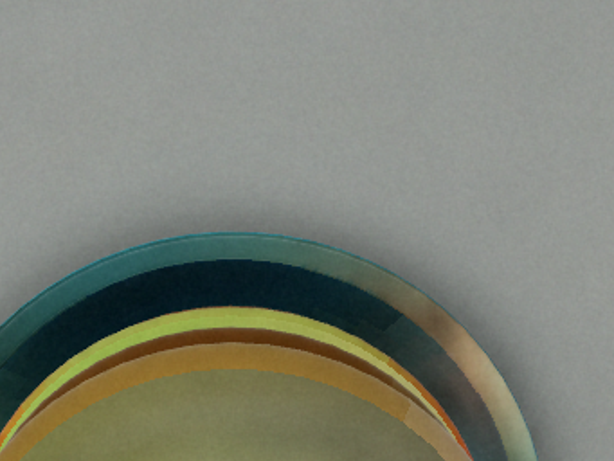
**Estimate the camera's range to point [494, 179].**
about 6.9 in

**How far away does point [135, 44] sit from the point where this was shot?**
about 6.7 in

**Which sits closer to the camera, point [78, 438] or point [81, 99], in this frame?**
point [78, 438]

**Let me know the depth of point [472, 395].**
about 6.1 in

**In three-dimensional space, how far apart are point [132, 40] and point [278, 162]?**
about 1.3 in

**Find the depth of point [132, 40].**
about 6.7 in

**i need the depth for point [278, 162]**
about 6.8 in

